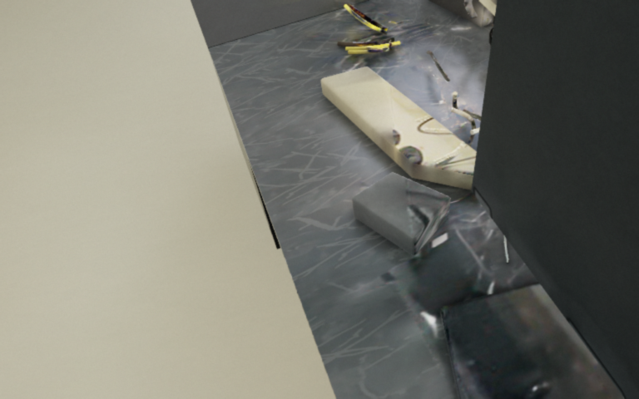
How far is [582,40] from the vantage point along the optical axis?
0.330m

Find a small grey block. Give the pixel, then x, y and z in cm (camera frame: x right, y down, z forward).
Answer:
(404, 217), at (9.7, 2.0, 61.0)

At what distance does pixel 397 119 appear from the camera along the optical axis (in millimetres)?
731

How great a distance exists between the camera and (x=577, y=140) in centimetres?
36.7

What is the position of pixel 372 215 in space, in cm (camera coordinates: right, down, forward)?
(6.2, 1.9, 62.7)

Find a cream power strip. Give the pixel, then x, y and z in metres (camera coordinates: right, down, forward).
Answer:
[449,165], at (0.162, -0.042, 0.664)

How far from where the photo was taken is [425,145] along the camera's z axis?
0.691m

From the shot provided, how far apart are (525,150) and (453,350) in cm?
21.2

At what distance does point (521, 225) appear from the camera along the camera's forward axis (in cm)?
48.5

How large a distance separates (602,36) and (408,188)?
0.341 metres

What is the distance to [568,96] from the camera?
36.0 centimetres

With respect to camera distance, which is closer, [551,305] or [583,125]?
[583,125]

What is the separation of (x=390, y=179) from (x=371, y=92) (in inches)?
7.15

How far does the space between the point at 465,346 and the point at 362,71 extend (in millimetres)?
450

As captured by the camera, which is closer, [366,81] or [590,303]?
[590,303]

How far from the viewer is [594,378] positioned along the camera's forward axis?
49.3 cm

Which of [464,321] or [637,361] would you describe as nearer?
[637,361]

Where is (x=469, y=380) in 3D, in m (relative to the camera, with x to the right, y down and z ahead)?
(0.142, 0.171, 0.506)

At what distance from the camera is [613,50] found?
0.307m
